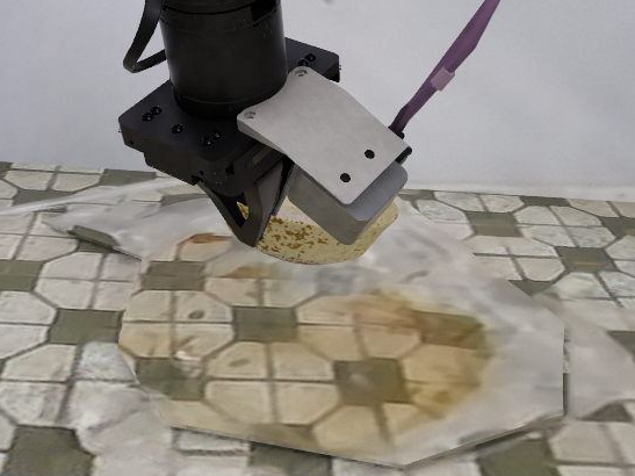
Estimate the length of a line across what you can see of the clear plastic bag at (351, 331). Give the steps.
True span ≈ 28.9 cm
Edges: (122, 327), (563, 335)
Span in pixels = sqrt((563 - 122)^2 + (335 - 327)^2) = 441 px
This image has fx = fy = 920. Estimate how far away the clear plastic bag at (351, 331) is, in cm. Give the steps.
Depth = focal length * true span / span in pixels = 920 * 28.9 / 441 = 60.3 cm
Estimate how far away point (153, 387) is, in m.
0.521
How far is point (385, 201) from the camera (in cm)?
42.1
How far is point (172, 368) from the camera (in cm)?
53.8
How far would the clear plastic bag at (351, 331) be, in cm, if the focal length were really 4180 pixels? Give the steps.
Depth = focal length * true span / span in pixels = 4180 * 28.9 / 441 = 273.9 cm
